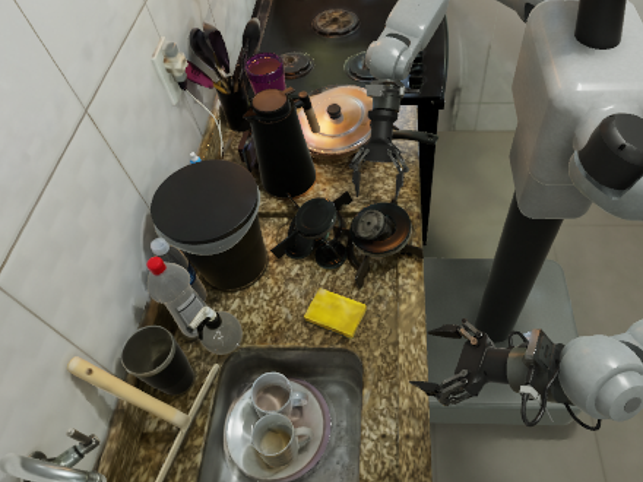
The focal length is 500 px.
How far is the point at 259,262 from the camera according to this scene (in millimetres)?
1150

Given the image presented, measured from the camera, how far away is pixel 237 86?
4.557 ft

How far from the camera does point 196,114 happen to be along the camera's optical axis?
4.360 feet

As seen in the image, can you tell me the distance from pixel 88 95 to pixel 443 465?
1542mm

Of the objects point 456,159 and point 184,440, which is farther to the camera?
point 456,159

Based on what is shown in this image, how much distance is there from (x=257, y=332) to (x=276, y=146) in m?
0.42

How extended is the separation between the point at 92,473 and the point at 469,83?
2258mm

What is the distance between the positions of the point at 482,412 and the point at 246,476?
0.85 meters

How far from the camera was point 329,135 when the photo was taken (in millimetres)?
1328

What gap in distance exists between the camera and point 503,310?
1.47m

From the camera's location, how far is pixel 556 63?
776mm

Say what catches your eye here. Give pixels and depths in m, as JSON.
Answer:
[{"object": "black tumbler", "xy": [146, 360], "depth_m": 1.014}, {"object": "black thermos jug", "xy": [291, 164], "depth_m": 1.201}, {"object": "black bin", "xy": [189, 216], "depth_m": 0.996}, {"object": "cream squeegee", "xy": [132, 395], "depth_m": 0.900}, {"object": "white mug", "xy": [265, 399], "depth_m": 1.136}, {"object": "wall plug adapter", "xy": [179, 64], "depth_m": 1.120}]

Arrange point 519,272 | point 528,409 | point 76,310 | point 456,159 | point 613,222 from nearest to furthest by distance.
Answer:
point 76,310
point 519,272
point 528,409
point 613,222
point 456,159

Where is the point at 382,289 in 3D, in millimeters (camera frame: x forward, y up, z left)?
(1128, -111, -140)

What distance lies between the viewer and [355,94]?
4.584 ft

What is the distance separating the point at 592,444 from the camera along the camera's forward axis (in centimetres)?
166.9

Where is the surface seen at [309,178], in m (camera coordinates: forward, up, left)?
(1.269, 0.157, 0.029)

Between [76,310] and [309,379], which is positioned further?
[309,379]
